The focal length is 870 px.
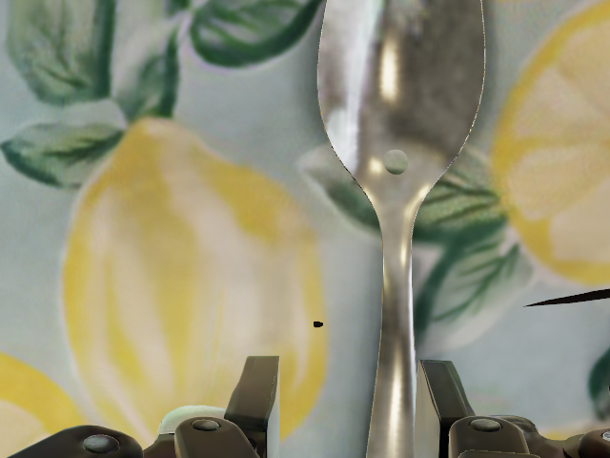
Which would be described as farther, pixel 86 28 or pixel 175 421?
pixel 86 28

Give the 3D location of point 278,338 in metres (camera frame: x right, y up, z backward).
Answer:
(-0.006, -0.027, -0.214)

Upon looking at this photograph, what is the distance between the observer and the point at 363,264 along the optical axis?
20.7cm

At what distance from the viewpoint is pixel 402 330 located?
19.8 centimetres

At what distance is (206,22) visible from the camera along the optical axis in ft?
0.658

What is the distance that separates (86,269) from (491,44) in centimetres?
11.1

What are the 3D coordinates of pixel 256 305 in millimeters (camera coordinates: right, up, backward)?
(-12, -19, -213)

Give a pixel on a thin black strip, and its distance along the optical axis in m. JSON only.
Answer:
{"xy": [591, 295], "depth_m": 0.208}

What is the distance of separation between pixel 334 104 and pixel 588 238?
6.9 centimetres

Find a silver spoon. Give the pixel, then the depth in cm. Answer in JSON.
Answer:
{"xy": [436, 76], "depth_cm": 19.5}

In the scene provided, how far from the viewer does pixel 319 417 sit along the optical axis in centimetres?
21.7

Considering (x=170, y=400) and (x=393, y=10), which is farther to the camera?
(x=170, y=400)

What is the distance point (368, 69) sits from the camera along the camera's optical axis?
0.640ft

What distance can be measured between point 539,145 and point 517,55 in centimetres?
2.2

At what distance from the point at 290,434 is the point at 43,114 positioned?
9.8 cm

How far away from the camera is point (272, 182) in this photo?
20.7 cm

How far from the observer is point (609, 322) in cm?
21.0

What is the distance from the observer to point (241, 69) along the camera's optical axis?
0.203 meters

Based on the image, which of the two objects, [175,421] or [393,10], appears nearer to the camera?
[175,421]
